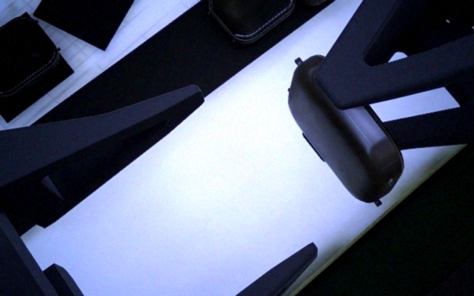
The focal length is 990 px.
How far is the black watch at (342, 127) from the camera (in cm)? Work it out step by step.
Actual size ≈ 5.0 cm
Edge pixels: (297, 67), (390, 190)
Size in pixels = √((390 - 297)² + (190 - 67)²) = 154 px
Distance from the camera = focal length · actual size / size in pixels = 990 · 5.0 / 154 = 32.1 cm
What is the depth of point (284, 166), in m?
0.606
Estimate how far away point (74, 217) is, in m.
0.599
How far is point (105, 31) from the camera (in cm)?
62.7
